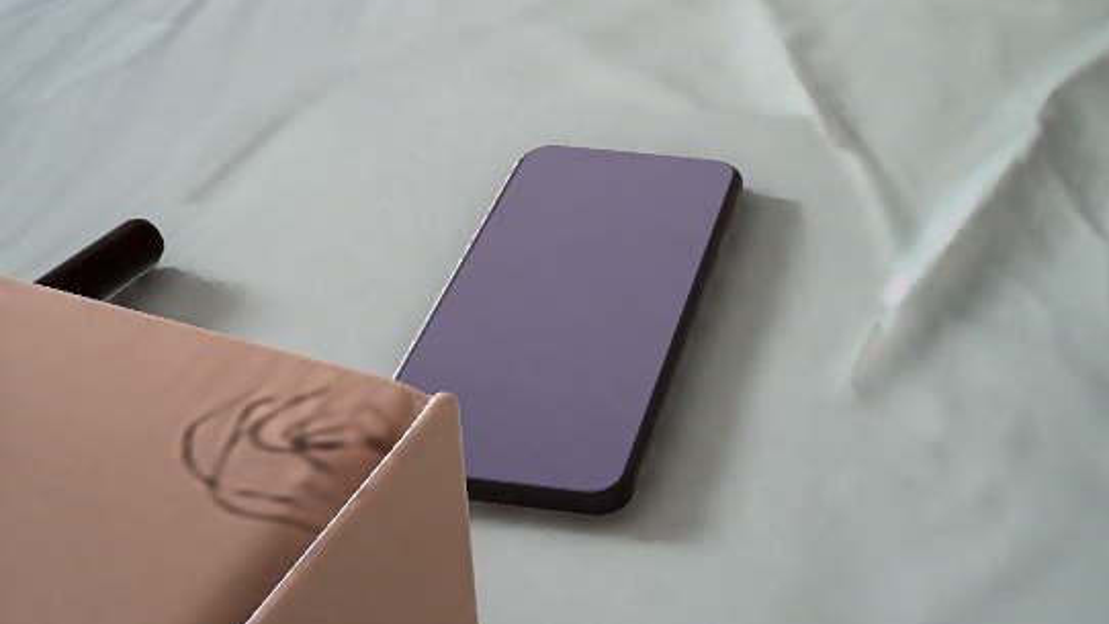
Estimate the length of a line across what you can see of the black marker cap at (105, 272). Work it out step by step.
True size ≈ 1.5 cm
Edges: (88, 245), (118, 291)
Apparent size = √((118 − 88)² + (291 − 245)²) = 55 px
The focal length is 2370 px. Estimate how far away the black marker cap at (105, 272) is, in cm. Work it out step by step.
Depth = focal length × true size ÷ apparent size = 2370 × 1.5 ÷ 55 = 64.6 cm
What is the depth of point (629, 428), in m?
0.570
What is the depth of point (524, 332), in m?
0.607
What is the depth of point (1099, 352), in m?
0.596
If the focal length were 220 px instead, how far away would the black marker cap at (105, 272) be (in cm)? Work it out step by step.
Depth = focal length × true size ÷ apparent size = 220 × 1.5 ÷ 55 = 6.0 cm
